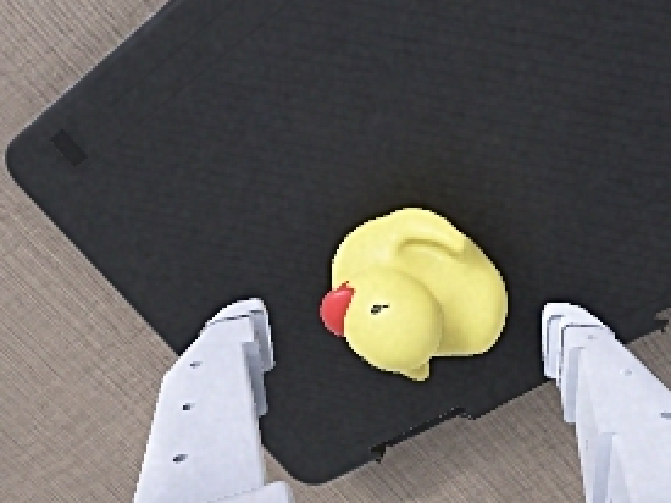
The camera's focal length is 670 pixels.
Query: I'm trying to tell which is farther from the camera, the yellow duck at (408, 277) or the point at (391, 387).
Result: the point at (391, 387)
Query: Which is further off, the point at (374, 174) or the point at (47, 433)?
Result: the point at (47, 433)
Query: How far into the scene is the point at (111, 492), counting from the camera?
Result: 23.1 centimeters
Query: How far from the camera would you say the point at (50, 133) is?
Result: 14.7 centimeters
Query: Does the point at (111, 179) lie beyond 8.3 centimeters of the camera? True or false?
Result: true
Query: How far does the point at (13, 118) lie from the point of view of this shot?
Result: 17.3 centimeters
